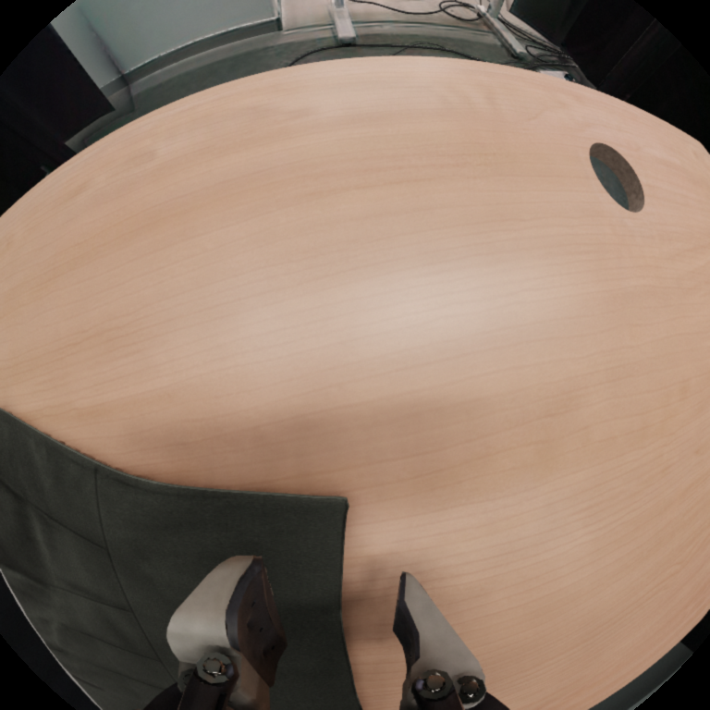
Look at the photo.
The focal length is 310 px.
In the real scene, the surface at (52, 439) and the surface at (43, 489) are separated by 1.5 inches, point to point.
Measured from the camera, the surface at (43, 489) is 4.1 inches away.
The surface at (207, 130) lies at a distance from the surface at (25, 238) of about 6.0 inches.
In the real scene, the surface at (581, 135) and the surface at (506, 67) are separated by 2.5 inches, point to point.
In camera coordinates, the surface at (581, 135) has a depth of 4.6 inches.
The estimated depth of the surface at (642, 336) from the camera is 4.4 inches.
